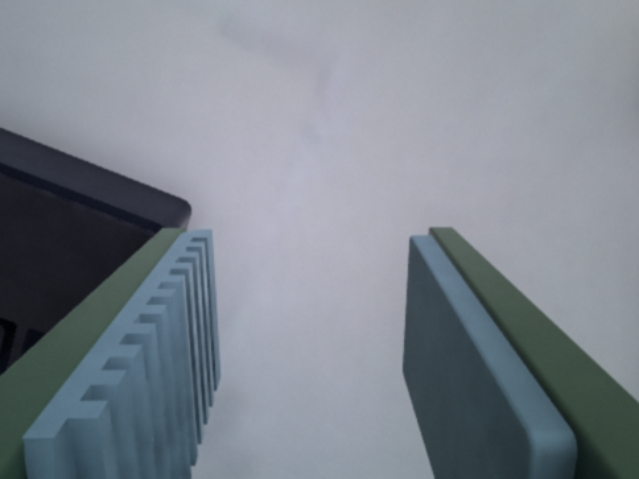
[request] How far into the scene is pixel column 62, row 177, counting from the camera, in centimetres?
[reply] About 10.9 centimetres.
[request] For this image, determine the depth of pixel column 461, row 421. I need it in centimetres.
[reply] Approximately 5.2 centimetres.
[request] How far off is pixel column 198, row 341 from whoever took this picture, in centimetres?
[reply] Approximately 7.0 centimetres.
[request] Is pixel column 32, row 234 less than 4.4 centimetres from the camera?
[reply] no
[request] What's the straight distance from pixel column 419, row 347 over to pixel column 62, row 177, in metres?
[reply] I get 0.079 metres.
